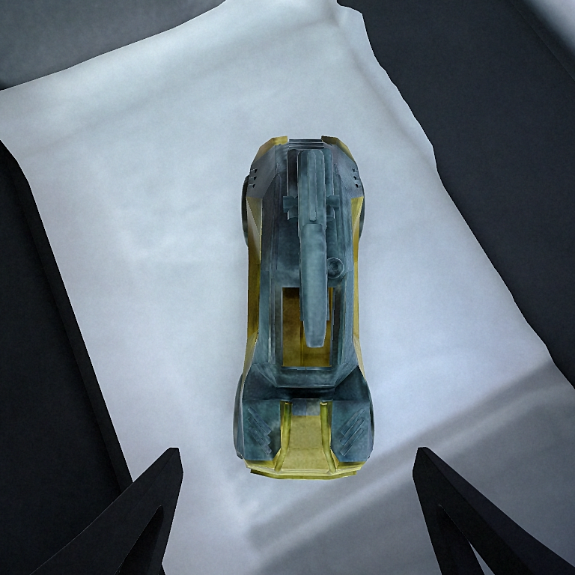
Operator: How far off is the blue grey toy gun at column 305, row 185 from whoever took this picture? Round it.
Robot: Approx. 8 cm
Operator: Which way should you move, and how far in each direction, so you point directly at the blue grey toy gun at column 305, row 185? Round it.
Robot: 0 cm right, 9 cm up
Operator: sideways move needed to align with the spot at pixel column 559, row 115? Round it.
Robot: 11 cm right
Operator: Give me the in-plane correction for aiming the gripper at the spot at pixel column 92, row 55. Round it.
Robot: 14 cm left, 17 cm up
Operator: Is the spot at pixel column 92, row 55 still farther away than 40 cm along the line the tool tip is pointing? Return a boolean.
Robot: False
Operator: The spot at pixel column 559, row 115 — depth? Round it.
Robot: Approx. 11 cm
Operator: How far left/right must the TCP travel to sit in line with the spot at pixel column 49, row 158? Round it.
Robot: 17 cm left
Operator: What vertical correction in the tool frame aligns the tool tip with the spot at pixel column 559, row 115? Round it.
Robot: 11 cm up
